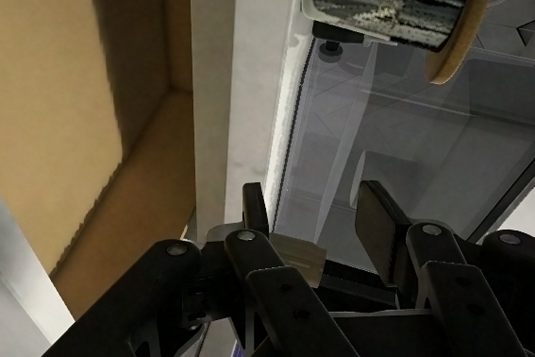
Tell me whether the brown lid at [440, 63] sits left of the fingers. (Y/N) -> N
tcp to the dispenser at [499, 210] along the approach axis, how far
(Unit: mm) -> 300 millimetres from the fingertips.
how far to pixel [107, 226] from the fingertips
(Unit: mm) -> That's about 427 millimetres.
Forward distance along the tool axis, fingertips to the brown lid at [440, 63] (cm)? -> Roughly 14.8 centimetres ahead of the tips.
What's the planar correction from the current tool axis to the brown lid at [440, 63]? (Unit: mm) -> The gripper should go 112 millimetres right and 27 millimetres up.
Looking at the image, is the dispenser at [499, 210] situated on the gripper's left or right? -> The answer is right.
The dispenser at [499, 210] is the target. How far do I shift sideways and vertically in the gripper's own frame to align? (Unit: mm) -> The in-plane displacement from the gripper axis to the dispenser at [499, 210] amounts to 286 millimetres right and 159 millimetres down.
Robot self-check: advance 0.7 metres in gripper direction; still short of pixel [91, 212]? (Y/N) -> N
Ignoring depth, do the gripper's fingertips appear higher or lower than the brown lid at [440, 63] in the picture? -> The gripper's fingertips are lower in the picture.
